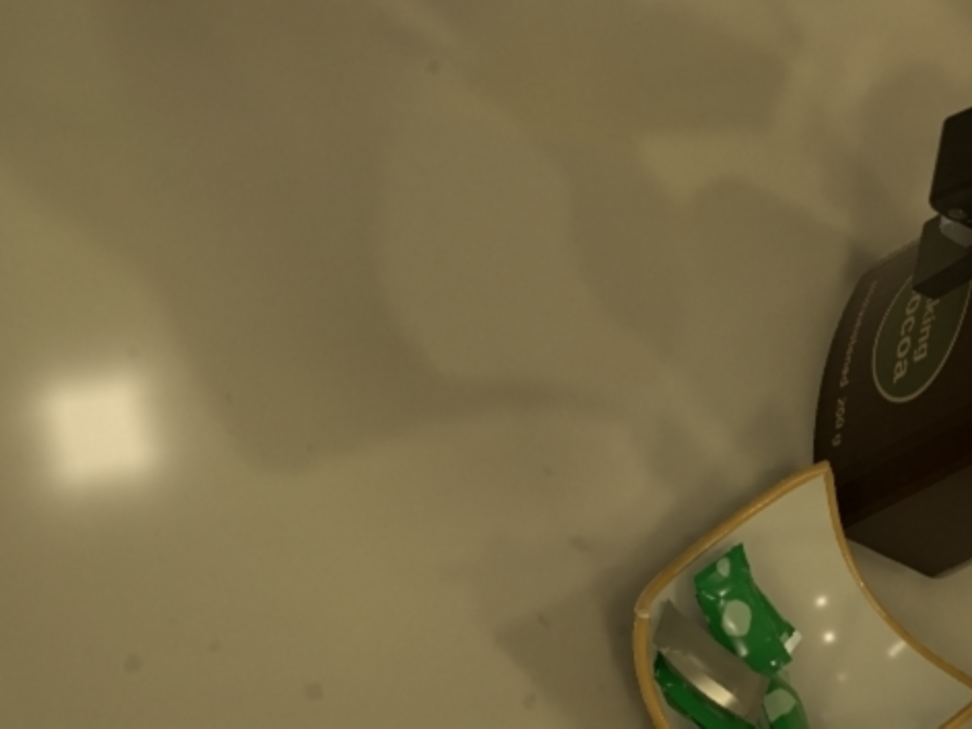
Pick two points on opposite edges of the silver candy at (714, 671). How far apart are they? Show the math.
Actual size ≈ 3.8 cm
Opposite edges: (657, 626), (761, 708)
Size in the image = √((761 - 657)² + (708 - 626)²) = 132 px
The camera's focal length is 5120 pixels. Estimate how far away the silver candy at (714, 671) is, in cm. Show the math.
Depth = focal length × actual size / size in the image = 5120 × 3.8 / 132 = 147.4 cm
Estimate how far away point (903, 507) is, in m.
1.449
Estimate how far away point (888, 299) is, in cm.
147.4
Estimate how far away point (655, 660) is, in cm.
140.4
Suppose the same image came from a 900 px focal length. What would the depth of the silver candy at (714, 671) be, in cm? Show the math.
Depth = focal length × actual size / size in the image = 900 × 3.8 / 132 = 25.9 cm
